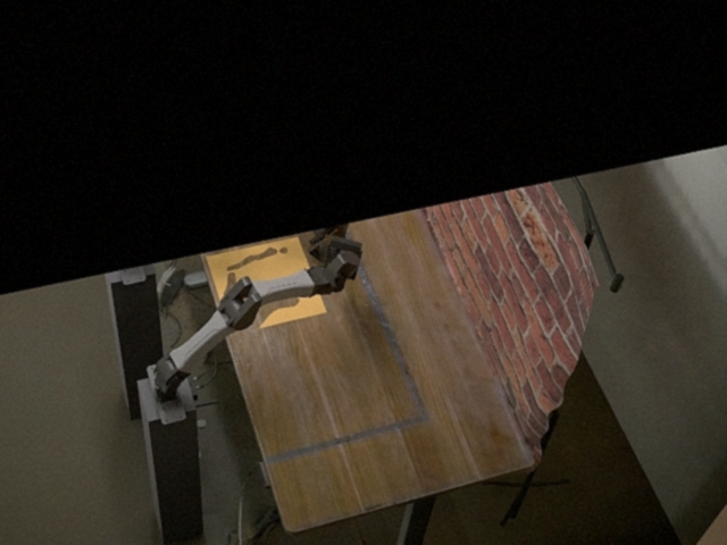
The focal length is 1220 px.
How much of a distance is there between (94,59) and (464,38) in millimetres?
650

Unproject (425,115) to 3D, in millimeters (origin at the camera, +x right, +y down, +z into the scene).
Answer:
(105, -267, 2074)

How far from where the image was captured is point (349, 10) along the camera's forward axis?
2.209 m

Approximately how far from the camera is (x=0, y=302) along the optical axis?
15.399 feet

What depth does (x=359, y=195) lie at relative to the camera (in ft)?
6.436

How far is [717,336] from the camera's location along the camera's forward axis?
3791 mm

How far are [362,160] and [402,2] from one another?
39.3 cm

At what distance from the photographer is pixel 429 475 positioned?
11.311ft

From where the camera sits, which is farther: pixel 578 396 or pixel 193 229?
pixel 578 396

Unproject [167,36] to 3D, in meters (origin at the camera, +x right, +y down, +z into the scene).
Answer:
(-0.342, -0.411, 2.133)

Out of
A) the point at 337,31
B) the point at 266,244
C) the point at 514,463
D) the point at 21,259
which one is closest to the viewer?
the point at 21,259

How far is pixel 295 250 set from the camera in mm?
3870

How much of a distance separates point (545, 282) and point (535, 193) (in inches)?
9.23

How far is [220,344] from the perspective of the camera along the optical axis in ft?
15.302

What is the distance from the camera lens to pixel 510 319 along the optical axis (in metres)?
3.500

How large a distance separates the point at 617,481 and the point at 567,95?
2.628m

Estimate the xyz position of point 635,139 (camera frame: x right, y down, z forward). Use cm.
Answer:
(46.4, -22.8, 208.5)

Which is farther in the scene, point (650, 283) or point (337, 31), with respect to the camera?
point (650, 283)

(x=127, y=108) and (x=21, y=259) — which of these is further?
(x=127, y=108)

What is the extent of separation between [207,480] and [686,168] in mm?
1958

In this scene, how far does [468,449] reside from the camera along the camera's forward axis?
350.6cm

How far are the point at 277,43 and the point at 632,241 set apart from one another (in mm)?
2323

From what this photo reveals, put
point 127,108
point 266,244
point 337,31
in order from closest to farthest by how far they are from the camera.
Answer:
point 127,108, point 337,31, point 266,244
